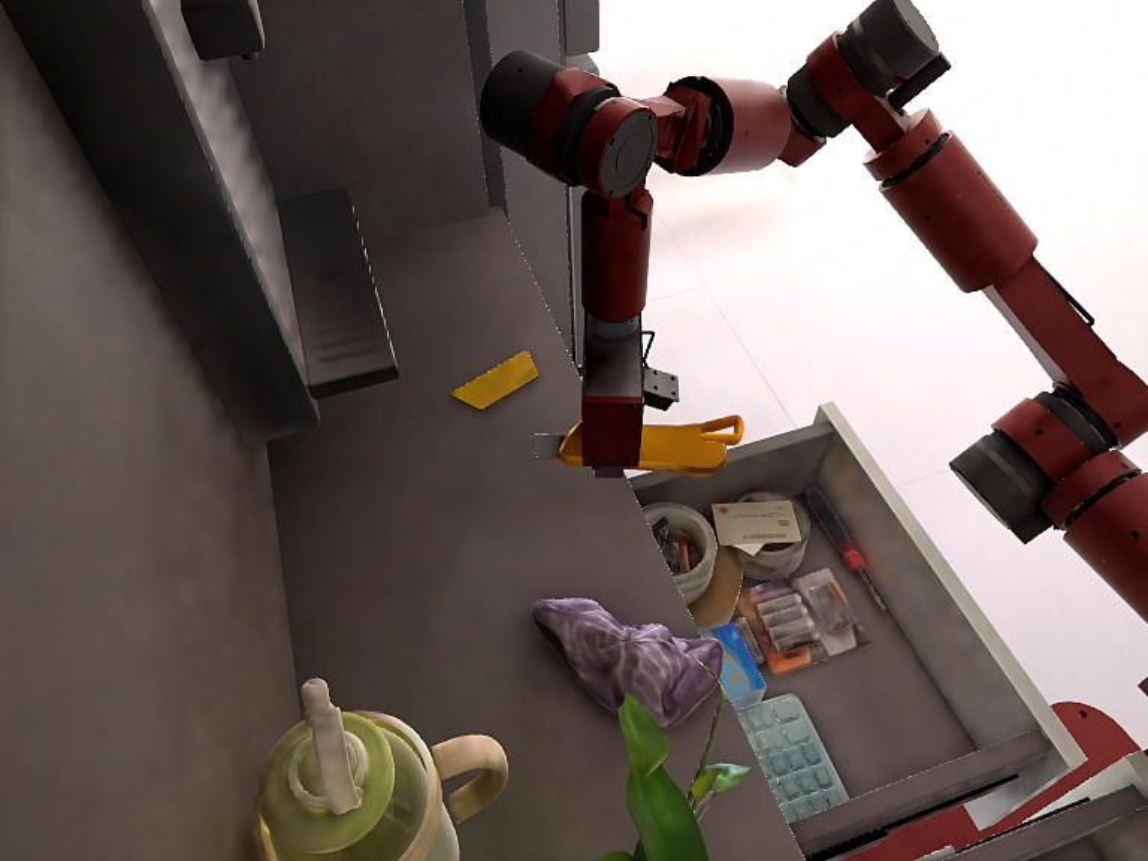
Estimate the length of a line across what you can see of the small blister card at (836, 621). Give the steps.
Real size: about 9.0 cm
Edges: (811, 574), (851, 650)
Size in pixels = sqrt((851 - 811)^2 + (650 - 574)^2) = 86 px
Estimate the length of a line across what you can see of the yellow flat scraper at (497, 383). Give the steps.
Real size: about 9.1 cm
Edges: (464, 402), (533, 363)
Size in pixels = sqrt((533 - 464)^2 + (402 - 363)^2) = 79 px
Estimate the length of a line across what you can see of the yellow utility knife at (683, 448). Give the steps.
Real size: about 4.5 cm
Edges: (681, 424), (687, 475)
Size in pixels = sqrt((687 - 681)^2 + (475 - 424)^2) = 51 px
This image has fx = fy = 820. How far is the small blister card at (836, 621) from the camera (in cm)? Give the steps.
Depth = focal length * real size / size in pixels = 820 * 9.0 / 86 = 85.8 cm
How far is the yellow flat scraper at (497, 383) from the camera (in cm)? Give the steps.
Depth = focal length * real size / size in pixels = 820 * 9.1 / 79 = 94.5 cm
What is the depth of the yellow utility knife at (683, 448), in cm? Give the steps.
Depth = focal length * real size / size in pixels = 820 * 4.5 / 51 = 72.4 cm
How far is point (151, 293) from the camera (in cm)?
58.5
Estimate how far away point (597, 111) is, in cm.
47.7
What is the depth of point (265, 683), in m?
0.597
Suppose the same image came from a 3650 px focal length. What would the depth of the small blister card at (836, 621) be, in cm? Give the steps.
Depth = focal length * real size / size in pixels = 3650 * 9.0 / 86 = 382.0 cm
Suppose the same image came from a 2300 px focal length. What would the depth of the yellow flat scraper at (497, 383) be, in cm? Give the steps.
Depth = focal length * real size / size in pixels = 2300 * 9.1 / 79 = 264.9 cm
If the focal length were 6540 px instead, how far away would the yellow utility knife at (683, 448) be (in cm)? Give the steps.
Depth = focal length * real size / size in pixels = 6540 * 4.5 / 51 = 577.1 cm
